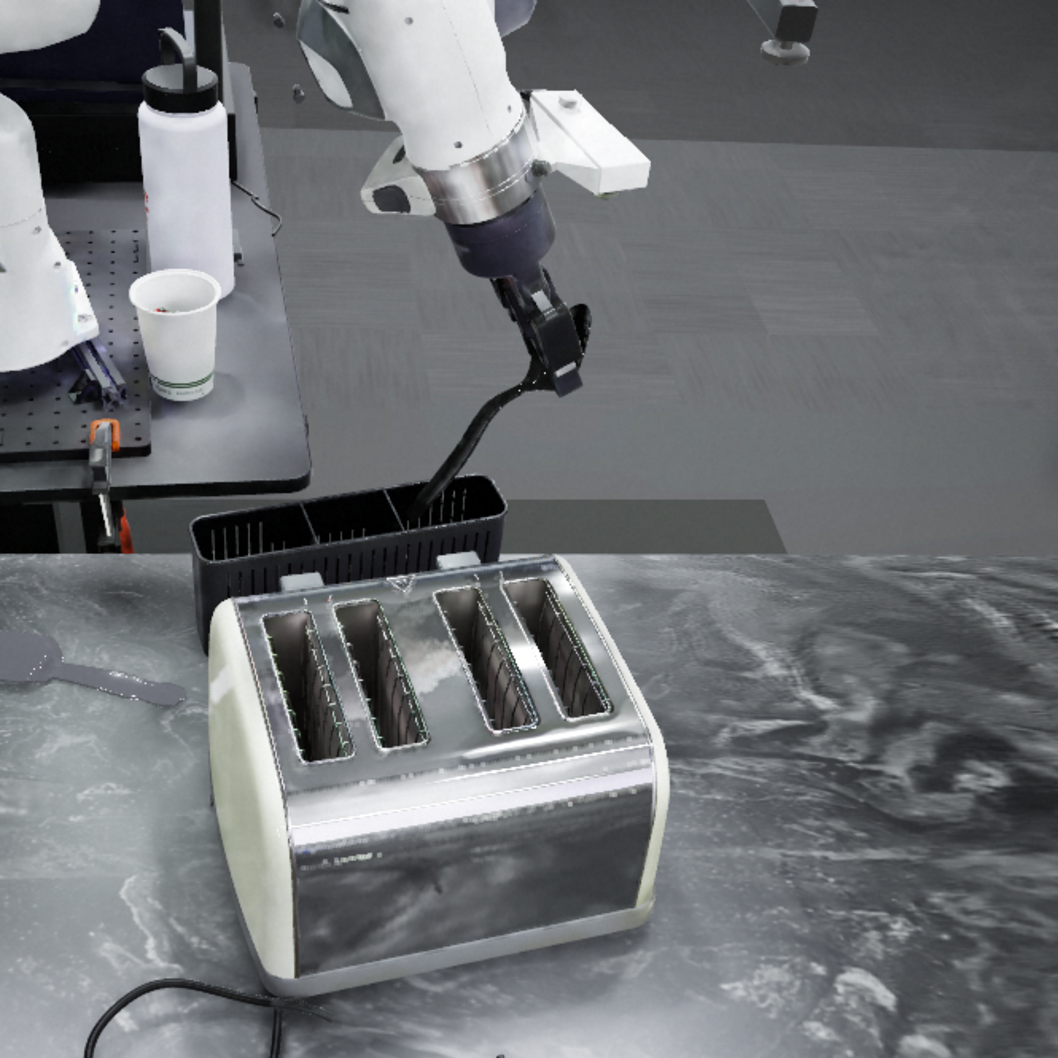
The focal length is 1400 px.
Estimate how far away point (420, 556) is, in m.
1.156
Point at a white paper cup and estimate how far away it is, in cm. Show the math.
Position in the image: (182, 353)
Edge pixels: (175, 269), (175, 400)
Span in pixels = 400 − 269 = 131 px
True span ≈ 13.1 cm
Distance from the camera = focal length × true span / span in pixels = 1400 × 13.1 / 131 = 140.0 cm
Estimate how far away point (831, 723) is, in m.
1.159
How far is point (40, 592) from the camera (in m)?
1.211
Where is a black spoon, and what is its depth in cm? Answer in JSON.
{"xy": [455, 458], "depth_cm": 115.0}
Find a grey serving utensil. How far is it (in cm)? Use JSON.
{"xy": [23, 664], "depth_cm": 113.0}
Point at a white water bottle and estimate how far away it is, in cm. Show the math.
Position in the image: (175, 155)
Edge pixels: (141, 166), (229, 162)
Span in pixels = √((229 − 141)² + (166 − 162)²) = 88 px
True span ≈ 9.1 cm
Distance from the camera = focal length × true span / span in pixels = 1400 × 9.1 / 88 = 144.8 cm
